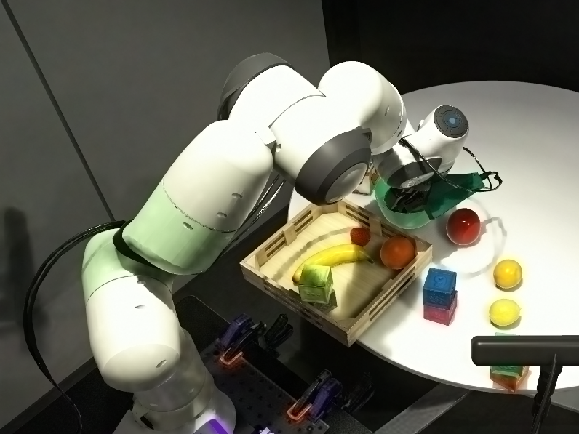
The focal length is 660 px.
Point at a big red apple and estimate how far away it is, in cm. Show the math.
Pixel: (468, 222)
Opposite edges: (463, 207), (463, 244)
Apparent size = 244 - 207 = 37 px
True size ~ 8.1 cm
Depth = focal length * true size / apparent size = 660 * 8.1 / 37 = 144.5 cm
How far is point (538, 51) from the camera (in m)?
2.01
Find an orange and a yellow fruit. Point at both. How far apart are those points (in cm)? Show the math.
Orange: pixel (396, 248), depth ~ 138.2 cm
Yellow fruit: pixel (497, 310), depth ~ 128.7 cm
Difference across the image ~ 22.9 cm
Depth difference = 138.2 - 128.7 = 9.5 cm
Straight-line distance = sqrt(difference across the image**2 + depth difference**2) = sqrt(22.9**2 + 9.5**2) = 24.8 cm
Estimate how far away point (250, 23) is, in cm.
208.7
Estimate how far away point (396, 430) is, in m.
1.96
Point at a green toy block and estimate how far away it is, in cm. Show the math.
Pixel: (316, 275)
Opposite edges: (313, 302), (317, 265)
Apparent size = sqrt((317 - 313)**2 + (302 - 265)**2) = 37 px
True size ~ 7.4 cm
Depth = focal length * true size / apparent size = 660 * 7.4 / 37 = 132.0 cm
